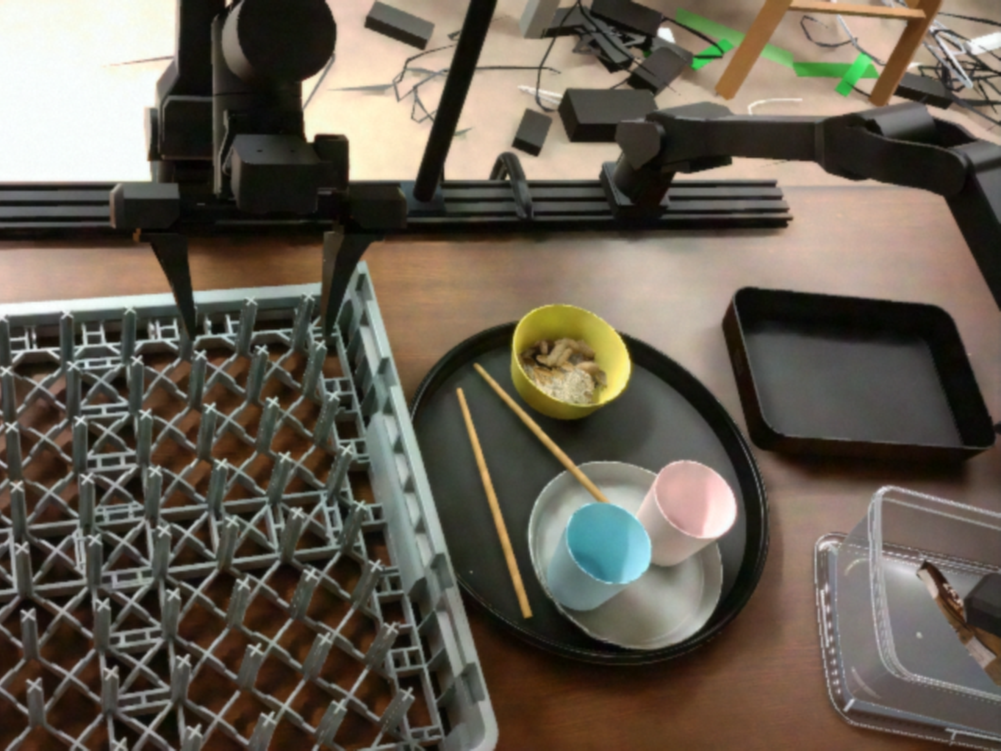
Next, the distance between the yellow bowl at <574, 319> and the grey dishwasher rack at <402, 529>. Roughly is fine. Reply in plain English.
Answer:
The distance separating the yellow bowl at <574, 319> and the grey dishwasher rack at <402, 529> is roughly 32 cm.
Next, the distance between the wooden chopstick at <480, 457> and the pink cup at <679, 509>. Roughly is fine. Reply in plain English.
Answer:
The distance separating the wooden chopstick at <480, 457> and the pink cup at <679, 509> is roughly 19 cm.
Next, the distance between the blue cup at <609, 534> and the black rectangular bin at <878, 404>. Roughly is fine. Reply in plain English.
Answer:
The distance separating the blue cup at <609, 534> and the black rectangular bin at <878, 404> is roughly 41 cm.
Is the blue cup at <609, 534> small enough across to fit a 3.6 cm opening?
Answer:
no
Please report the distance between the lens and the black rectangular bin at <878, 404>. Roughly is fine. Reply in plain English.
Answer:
Looking through the camera, the black rectangular bin at <878, 404> is about 128 cm away.
